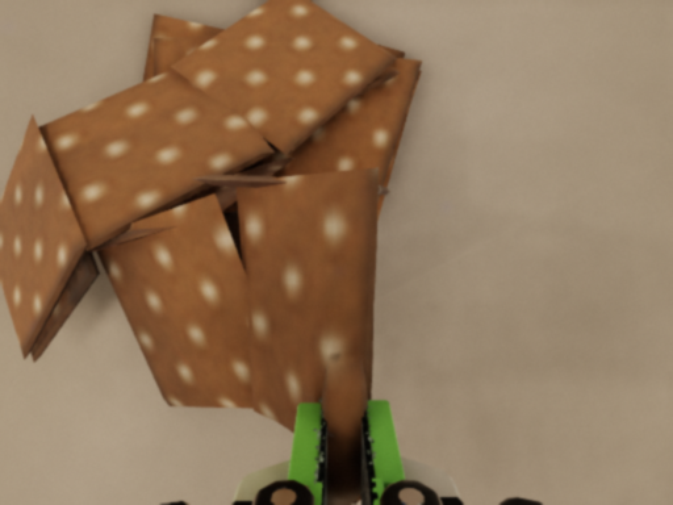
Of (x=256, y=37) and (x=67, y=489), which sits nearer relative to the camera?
(x=256, y=37)

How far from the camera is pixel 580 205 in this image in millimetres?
269

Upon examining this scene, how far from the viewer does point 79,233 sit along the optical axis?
0.577 ft

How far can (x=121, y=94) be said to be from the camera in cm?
21.7

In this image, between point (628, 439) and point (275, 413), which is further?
point (628, 439)

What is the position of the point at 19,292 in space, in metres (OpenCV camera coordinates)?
(-0.159, 0.020, 0.212)

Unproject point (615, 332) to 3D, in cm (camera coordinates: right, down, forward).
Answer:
(18.6, 5.3, 28.1)

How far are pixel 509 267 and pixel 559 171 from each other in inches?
2.65

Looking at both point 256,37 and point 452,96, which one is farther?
point 452,96

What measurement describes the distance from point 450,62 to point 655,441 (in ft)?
0.954

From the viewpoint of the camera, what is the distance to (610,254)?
0.898ft

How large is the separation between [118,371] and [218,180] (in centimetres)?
20.4

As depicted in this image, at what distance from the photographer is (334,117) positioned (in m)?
0.237

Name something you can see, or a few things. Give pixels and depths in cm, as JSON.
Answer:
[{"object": "brown polka-dot cloth", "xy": [305, 122], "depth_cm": 21.0}]

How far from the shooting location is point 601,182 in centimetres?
26.7

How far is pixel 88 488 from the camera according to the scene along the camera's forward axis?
0.298m

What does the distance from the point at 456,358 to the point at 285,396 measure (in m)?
0.169

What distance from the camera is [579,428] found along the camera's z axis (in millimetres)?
291
